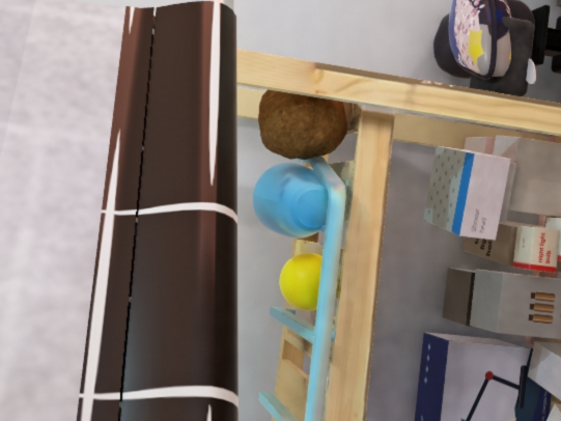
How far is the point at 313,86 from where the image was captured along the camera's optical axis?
1.070 m

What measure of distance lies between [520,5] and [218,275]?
4.174 ft

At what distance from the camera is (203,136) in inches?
7.48

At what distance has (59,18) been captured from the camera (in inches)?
8.32

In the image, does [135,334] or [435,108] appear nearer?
[135,334]

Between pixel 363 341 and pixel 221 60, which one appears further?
pixel 363 341

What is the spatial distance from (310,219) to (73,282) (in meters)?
0.911

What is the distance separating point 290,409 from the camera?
1.272 m

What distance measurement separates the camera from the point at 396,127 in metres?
1.430

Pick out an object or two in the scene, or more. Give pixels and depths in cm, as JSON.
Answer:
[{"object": "long white box", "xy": [544, 367], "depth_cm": 133.0}, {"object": "school bag", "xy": [476, 19], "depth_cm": 123.5}, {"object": "blue container", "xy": [297, 211], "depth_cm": 106.9}]

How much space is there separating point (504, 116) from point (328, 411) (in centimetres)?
48.3

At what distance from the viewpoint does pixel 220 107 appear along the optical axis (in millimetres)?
197

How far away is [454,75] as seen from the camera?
1.423 m

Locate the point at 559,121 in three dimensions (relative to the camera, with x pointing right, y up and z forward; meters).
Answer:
(0.403, 0.128, 1.157)

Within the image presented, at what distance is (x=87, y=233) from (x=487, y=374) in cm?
128.2

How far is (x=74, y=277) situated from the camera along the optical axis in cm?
16.8

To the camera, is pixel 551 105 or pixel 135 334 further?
pixel 551 105

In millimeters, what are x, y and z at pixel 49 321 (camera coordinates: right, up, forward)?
(-47, -23, 161)
